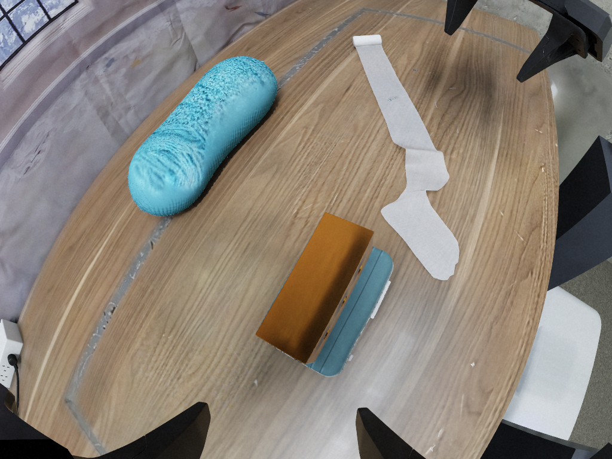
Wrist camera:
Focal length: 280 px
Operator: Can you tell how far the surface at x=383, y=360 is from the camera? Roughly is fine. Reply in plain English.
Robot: 22 cm.
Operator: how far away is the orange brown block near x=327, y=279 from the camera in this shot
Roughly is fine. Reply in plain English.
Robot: 18 cm or so.
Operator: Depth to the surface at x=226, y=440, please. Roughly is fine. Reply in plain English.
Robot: Estimated at 21 cm.
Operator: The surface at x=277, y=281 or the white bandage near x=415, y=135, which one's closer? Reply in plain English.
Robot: the surface at x=277, y=281
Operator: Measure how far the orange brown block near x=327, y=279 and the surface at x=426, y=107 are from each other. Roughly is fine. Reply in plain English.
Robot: The distance is about 31 cm.
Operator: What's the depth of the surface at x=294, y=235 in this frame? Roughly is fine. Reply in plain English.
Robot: The surface at x=294, y=235 sits about 30 cm away.
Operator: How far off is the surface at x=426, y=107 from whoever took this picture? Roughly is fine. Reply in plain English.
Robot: It's about 35 cm away.
